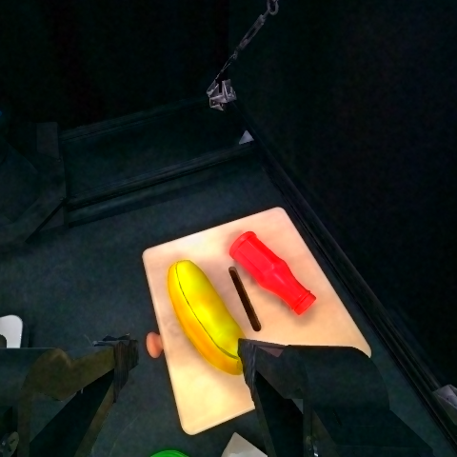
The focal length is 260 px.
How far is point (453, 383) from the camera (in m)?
0.256
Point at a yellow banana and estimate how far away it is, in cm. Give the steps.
Pixel: (192, 305)
Edges: (186, 333), (226, 307)
Span in pixels = √((226 − 186)² + (333 − 307)²) = 48 px
Physical span ≈ 3.4 cm
Depth = focal length × physical span ÷ span in pixels = 260 × 3.4 ÷ 48 = 18.4 cm
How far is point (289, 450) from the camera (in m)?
0.086
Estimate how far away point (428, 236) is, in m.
0.226
